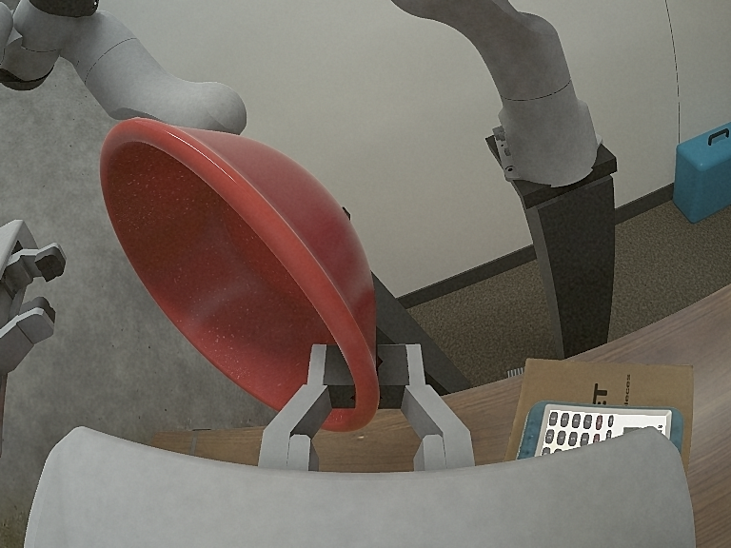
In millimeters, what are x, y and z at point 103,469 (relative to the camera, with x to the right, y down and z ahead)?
(-72, 54, 61)

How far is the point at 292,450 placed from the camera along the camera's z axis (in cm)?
8.0

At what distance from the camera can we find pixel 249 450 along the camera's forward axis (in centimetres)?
47.3

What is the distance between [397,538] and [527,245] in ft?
4.795

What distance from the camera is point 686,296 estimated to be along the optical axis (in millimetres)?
853

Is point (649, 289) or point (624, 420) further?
point (649, 289)

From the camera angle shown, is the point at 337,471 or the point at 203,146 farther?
the point at 337,471

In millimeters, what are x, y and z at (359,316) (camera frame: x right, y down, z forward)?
(-2, 11, 90)

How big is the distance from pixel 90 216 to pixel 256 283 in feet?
2.852

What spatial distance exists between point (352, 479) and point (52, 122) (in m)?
1.175

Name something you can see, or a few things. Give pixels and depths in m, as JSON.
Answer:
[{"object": "red bowl", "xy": [250, 235], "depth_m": 0.173}]

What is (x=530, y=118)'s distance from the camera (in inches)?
14.73

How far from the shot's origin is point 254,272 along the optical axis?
195mm

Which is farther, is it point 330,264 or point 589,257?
point 589,257

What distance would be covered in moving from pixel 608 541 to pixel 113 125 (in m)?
1.313

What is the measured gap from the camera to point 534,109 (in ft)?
1.181

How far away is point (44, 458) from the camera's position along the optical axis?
1.281ft

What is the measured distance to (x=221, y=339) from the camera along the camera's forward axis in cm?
19.1
